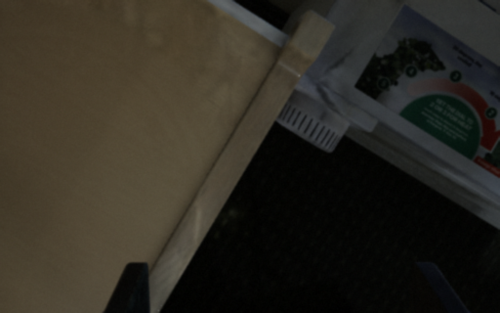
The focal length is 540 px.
Operator: How far away from the fingertips is the point at x=38, y=233? Round it. Tell me briefly.
Robot: The gap is 21cm.
Operator: tool tip to the point at x=45, y=212, distance please
Round it. Tell me briefly.
Robot: 21cm, roughly.
Operator: How much lateral travel brings the tool tip in line with the point at x=362, y=66? Round it. Tell me briefly.
Robot: For the point at x=362, y=66: 8cm right.
